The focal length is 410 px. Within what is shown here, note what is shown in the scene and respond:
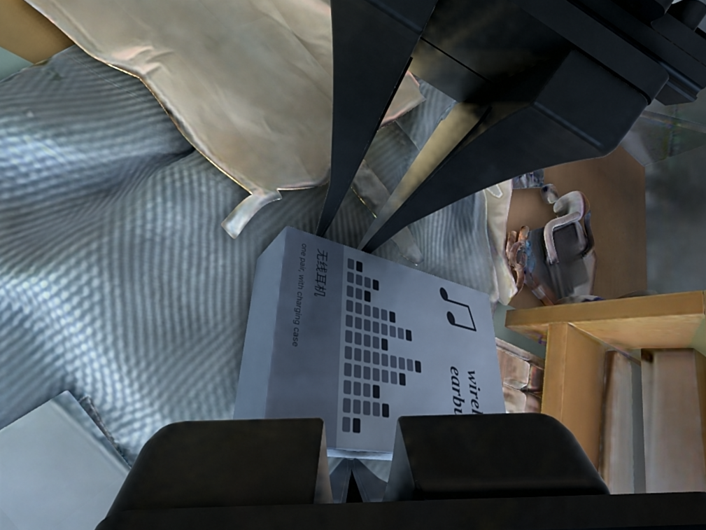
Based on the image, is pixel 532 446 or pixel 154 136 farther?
pixel 154 136

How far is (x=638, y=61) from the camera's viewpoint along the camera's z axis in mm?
76

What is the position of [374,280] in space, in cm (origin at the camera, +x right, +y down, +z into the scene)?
(0.9, 0.6, 16.6)

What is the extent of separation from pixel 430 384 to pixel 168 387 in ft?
0.322

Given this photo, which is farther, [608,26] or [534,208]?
[534,208]

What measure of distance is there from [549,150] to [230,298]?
0.419ft

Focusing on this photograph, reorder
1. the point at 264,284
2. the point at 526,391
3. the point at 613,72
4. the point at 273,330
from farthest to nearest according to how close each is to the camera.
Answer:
the point at 526,391, the point at 264,284, the point at 273,330, the point at 613,72

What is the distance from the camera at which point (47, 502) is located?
13.4 cm

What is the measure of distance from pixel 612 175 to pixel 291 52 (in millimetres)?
355

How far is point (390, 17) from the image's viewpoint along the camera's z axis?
0.254ft

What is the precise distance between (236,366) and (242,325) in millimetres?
16

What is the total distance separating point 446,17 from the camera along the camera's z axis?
9.7 cm

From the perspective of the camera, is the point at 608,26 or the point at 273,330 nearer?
the point at 608,26

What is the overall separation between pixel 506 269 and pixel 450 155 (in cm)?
16.6

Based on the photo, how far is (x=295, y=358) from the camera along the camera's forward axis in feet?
0.439

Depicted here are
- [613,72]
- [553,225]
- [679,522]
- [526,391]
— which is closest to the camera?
[679,522]

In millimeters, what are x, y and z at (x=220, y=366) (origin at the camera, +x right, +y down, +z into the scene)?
(-52, 40, 160)

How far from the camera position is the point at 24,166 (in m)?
0.152

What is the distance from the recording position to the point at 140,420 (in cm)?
14.8

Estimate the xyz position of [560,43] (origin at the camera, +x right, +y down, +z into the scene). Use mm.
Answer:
(40, -42, 79)

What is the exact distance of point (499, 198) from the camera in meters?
0.270

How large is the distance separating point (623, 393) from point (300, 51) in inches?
10.52

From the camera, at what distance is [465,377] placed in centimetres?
17.2
